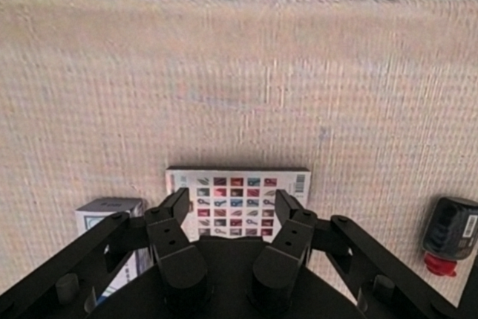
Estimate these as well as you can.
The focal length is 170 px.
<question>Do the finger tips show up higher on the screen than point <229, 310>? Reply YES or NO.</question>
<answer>YES.</answer>
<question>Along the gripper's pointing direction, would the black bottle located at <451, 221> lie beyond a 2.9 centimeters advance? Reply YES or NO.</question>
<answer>YES.</answer>
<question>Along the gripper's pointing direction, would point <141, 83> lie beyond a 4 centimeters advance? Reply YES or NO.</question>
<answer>YES.</answer>
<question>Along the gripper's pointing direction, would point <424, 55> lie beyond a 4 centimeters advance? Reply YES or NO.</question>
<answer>YES.</answer>
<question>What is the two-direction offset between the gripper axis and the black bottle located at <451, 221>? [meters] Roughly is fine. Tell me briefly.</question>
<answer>Move 0.27 meters right and 0.05 meters down.</answer>
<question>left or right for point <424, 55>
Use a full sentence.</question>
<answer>With the gripper as reference, point <424, 55> sits to the right.</answer>
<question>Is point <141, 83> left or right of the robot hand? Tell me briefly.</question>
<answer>To reach point <141, 83>, the hand has to go left.</answer>
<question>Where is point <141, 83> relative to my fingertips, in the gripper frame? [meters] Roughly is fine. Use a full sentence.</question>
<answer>Move the gripper 0.10 meters left, 0.11 meters up and 0.06 meters forward.</answer>
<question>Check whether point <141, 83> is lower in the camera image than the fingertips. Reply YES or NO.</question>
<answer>NO.</answer>
